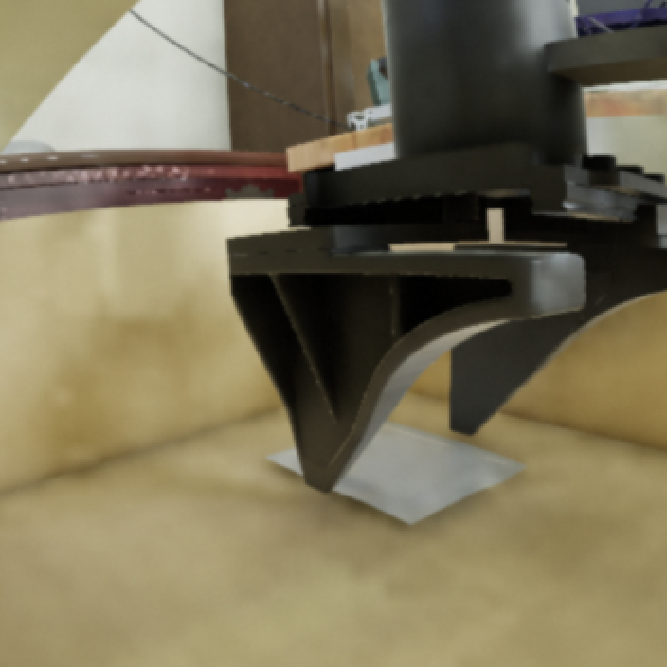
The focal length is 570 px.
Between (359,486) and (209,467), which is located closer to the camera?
(359,486)

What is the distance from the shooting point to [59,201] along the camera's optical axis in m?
0.769

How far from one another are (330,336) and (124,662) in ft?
0.330

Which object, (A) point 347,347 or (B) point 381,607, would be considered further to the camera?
(A) point 347,347

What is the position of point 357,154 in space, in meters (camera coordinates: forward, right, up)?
(0.330, 0.014, 0.106)

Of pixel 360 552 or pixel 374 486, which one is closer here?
pixel 360 552

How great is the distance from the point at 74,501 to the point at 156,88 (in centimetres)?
139.3

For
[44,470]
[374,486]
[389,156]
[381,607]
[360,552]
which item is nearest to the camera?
[381,607]

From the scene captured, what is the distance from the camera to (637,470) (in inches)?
7.68

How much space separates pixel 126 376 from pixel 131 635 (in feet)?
0.468

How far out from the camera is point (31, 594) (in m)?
0.133

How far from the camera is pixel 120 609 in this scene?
0.419ft

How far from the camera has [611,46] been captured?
11.6 cm

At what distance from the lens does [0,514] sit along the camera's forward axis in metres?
0.184

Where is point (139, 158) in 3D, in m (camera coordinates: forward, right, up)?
(0.837, -0.295, 0.281)

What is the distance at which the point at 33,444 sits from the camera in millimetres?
213

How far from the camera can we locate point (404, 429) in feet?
0.819

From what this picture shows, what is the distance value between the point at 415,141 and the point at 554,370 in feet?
0.475

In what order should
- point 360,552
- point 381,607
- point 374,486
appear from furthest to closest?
point 374,486
point 360,552
point 381,607

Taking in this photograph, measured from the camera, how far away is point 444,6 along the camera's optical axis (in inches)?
5.18

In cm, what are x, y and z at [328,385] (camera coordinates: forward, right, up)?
(16.2, -0.1, -1.5)

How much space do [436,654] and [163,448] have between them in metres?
0.175

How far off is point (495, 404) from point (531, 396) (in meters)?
0.051
